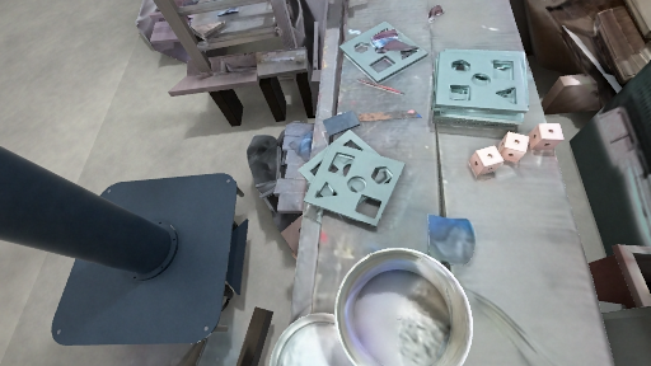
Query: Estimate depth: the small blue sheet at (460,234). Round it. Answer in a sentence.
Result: The camera is 0.41m from the small blue sheet at (460,234).
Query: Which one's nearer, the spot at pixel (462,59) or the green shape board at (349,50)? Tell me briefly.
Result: The spot at pixel (462,59), by the look of it.
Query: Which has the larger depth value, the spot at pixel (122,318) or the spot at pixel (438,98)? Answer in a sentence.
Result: The farther one is the spot at pixel (122,318).
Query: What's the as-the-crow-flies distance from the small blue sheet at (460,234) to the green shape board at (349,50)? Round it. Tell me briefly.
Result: Estimated: 0.43m.
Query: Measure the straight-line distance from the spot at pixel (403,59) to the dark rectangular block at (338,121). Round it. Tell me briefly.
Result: About 0.19m.
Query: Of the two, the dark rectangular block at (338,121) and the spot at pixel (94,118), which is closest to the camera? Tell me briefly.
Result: Looks like the dark rectangular block at (338,121).
